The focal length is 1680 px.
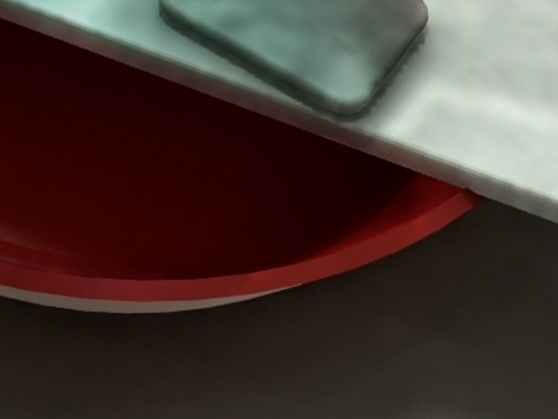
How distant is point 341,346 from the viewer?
0.372m

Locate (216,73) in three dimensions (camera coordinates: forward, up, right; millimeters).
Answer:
(343, 28, -13)

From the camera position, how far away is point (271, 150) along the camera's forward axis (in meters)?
0.395

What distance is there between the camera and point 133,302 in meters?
0.321

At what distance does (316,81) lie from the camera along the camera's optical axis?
340mm

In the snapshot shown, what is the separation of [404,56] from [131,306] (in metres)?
0.078

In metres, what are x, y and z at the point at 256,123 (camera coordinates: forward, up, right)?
(0.399, 0.020, -0.005)

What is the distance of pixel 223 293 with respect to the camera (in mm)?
320

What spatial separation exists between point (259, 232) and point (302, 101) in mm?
49

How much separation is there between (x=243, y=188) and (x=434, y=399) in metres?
0.066

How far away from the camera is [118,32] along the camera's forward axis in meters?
0.345

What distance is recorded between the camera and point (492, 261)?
391 mm

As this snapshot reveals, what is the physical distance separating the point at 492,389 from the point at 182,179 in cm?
8.5

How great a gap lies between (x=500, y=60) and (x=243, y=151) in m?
0.070

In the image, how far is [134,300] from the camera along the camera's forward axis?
1.040 ft

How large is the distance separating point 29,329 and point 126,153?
0.164ft

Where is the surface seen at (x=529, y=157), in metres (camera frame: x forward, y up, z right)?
(0.341, 0.011, 0.051)

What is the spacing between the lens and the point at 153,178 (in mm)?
386
